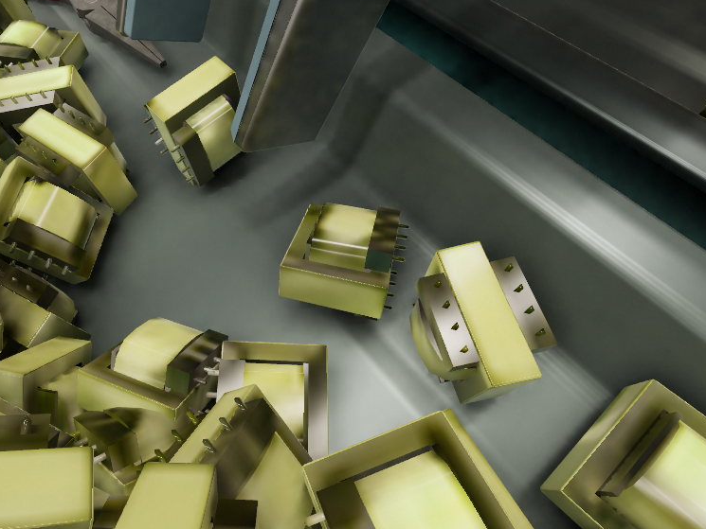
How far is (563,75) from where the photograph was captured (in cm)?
10.9

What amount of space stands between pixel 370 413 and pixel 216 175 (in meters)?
0.07

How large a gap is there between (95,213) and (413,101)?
0.257 ft

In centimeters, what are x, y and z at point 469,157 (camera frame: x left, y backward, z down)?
(-2.2, -10.0, -2.2)

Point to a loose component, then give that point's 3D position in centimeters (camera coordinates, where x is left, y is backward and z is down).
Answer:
(212, 92), at (3.2, -9.8, -3.9)

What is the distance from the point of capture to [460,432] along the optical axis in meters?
0.08

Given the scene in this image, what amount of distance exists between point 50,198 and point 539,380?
0.11 meters

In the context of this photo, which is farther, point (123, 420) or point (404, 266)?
point (404, 266)

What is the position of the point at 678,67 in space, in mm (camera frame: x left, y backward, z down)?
(-80, -138, -51)

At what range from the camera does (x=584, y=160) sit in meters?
0.13

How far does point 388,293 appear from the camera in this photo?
0.10 metres

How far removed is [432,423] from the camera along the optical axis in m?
0.06

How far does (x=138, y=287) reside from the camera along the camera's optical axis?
103mm

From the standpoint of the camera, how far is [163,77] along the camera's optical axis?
134 millimetres

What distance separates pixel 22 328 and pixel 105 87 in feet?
0.29

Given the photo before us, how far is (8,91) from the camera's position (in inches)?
4.01

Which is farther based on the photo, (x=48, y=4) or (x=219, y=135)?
(x=48, y=4)

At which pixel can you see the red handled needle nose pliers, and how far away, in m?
[101,7], 0.136 m

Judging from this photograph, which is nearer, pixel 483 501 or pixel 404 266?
pixel 483 501
